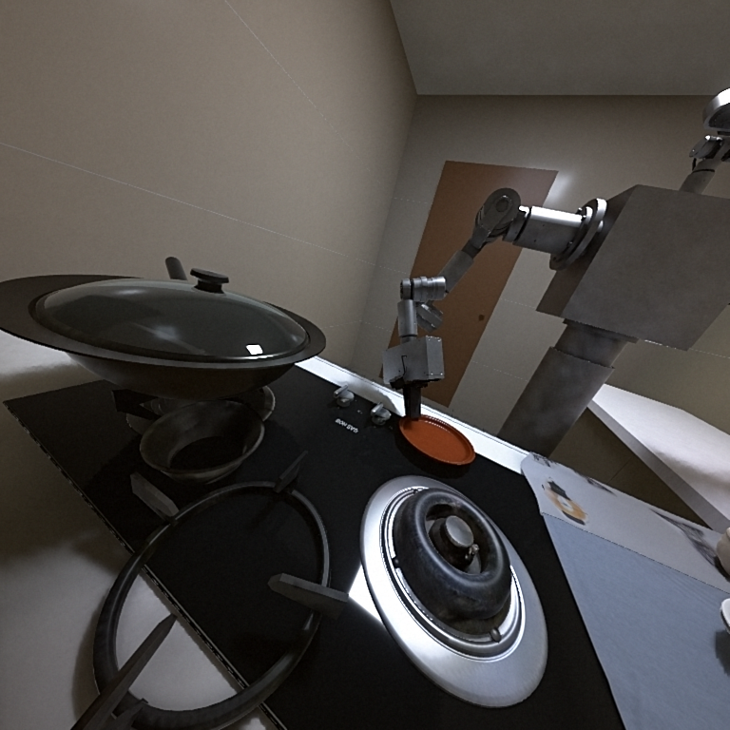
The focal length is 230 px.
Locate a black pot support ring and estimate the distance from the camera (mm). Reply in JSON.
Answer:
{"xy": [319, 600], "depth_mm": 174}

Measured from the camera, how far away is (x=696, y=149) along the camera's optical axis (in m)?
0.504

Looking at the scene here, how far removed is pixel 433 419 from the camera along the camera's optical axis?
0.511m

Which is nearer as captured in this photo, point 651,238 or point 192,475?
point 192,475

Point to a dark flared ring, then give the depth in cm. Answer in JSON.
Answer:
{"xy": [163, 444], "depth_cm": 28.3}

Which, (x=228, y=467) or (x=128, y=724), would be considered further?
(x=228, y=467)

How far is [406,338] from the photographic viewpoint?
20.08 inches

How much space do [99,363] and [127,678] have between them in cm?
23.0

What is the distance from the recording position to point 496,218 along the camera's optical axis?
57.6 centimetres

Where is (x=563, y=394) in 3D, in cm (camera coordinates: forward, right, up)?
(66.0, 57.1, -8.6)

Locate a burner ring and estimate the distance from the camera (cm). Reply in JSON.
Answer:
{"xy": [435, 571], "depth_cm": 21.7}

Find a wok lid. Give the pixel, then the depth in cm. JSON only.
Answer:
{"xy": [117, 311], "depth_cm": 22.9}

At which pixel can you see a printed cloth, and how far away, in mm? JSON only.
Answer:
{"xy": [606, 506], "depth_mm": 423}

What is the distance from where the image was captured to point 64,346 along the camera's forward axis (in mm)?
180

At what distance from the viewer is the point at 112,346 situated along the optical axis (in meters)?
0.206

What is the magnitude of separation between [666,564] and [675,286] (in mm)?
565

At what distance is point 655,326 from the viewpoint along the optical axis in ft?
1.798

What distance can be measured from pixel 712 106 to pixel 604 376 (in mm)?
570

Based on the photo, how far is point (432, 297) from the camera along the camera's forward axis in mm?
528

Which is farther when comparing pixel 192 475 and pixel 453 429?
pixel 453 429

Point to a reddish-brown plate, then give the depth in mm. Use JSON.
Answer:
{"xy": [450, 448], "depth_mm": 437}

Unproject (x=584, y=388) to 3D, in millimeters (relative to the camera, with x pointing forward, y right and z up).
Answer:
(637, 609, -65)

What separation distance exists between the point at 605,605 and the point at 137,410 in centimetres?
62.0
